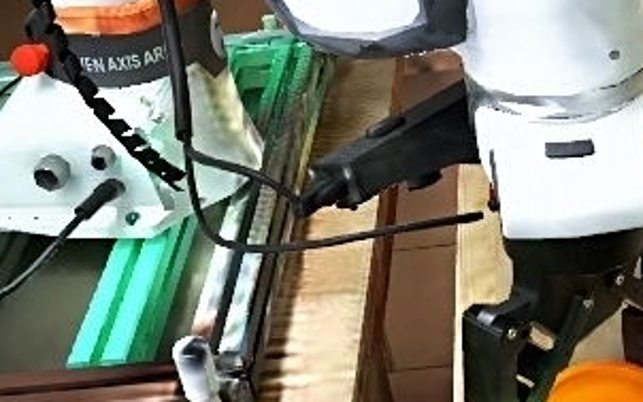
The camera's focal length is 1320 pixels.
<question>What is the distance between the camera and pixel x=460, y=96? Use a full sentence.</question>
<answer>In this image, the depth of pixel x=460, y=96 is roughly 669 millimeters.</answer>
<question>Distance of pixel x=265, y=317 from the lens? Use a full sentence.</question>
<answer>The distance from the camera to pixel x=265, y=317 comes out to 903 millimeters.</answer>
<question>What's the depth of pixel x=179, y=60 in this frame? Tell me briefly.</question>
<answer>The distance between the lens and pixel x=179, y=60 is 740 millimeters.</answer>
<question>Can you tell how far pixel x=580, y=160 is from the camera? Tell me briefly.</question>
<answer>Pixel x=580, y=160 sits 554 millimeters from the camera.</answer>
